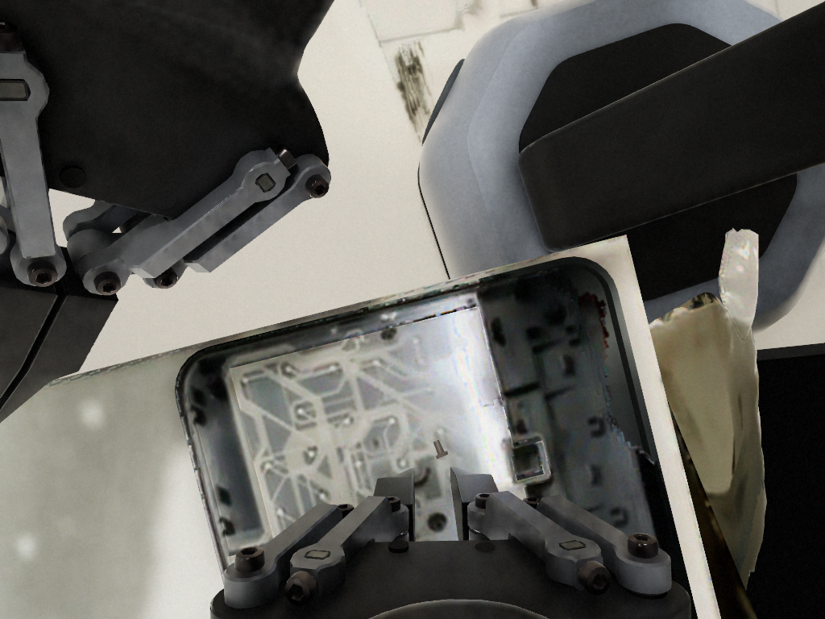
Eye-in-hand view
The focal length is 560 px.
- claw tip to the point at (534, 405) distance: 6 cm.
- nearest to gripper (the point at (333, 415) | the point at (600, 333)): The point at (333, 415).
